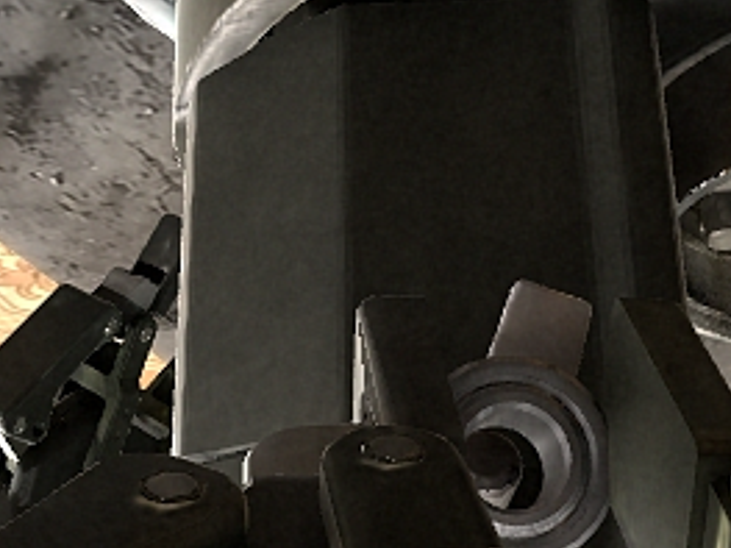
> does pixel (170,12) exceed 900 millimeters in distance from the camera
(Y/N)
N
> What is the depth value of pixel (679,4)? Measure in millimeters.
approx. 238 millimeters
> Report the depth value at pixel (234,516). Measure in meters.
approx. 0.119 meters
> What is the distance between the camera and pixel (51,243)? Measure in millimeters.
approx. 633 millimeters
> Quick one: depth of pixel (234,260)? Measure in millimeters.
approx. 237 millimeters
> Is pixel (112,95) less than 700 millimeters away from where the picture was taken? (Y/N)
Y
